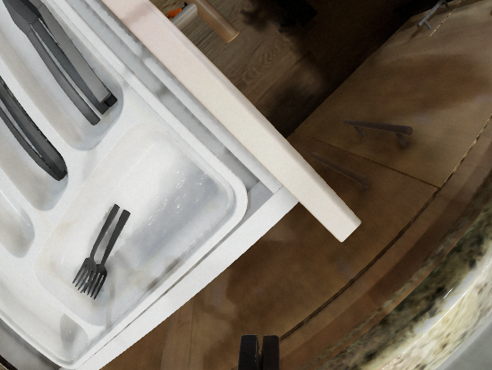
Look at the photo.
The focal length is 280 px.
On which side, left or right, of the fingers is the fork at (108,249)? left
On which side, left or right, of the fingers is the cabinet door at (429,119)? right
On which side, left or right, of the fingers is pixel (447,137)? right
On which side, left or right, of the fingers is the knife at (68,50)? left
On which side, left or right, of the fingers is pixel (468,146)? right
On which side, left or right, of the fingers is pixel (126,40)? left
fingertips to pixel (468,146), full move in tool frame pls right: 0.230 m, up: 0.076 m and forward: 0.165 m
